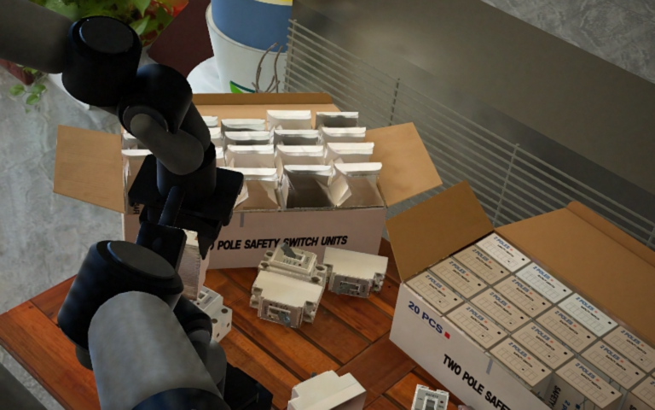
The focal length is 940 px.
<question>I'd like the distance from the camera to the carton at [558, 328]. (in centimeters) Tell me briefly.</question>
<answer>From the lens, the carton at [558, 328] is about 103.2 centimetres away.</answer>
<question>Whats the length of the carton at [558, 328]
(in centimeters) Tell me briefly.</question>
<answer>Measured along its longest side, the carton at [558, 328] is about 6.2 centimetres.</answer>
